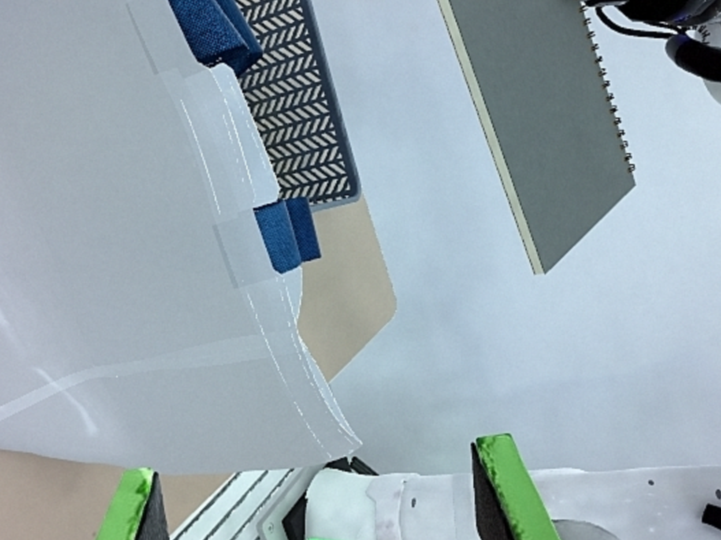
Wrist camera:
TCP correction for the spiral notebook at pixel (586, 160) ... 0.17 m to the right / 0.02 m up
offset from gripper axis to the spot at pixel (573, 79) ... 0.17 m to the right / 0.06 m up
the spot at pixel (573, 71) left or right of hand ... right
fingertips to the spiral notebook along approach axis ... 0.28 m
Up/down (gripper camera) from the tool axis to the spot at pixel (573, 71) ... up
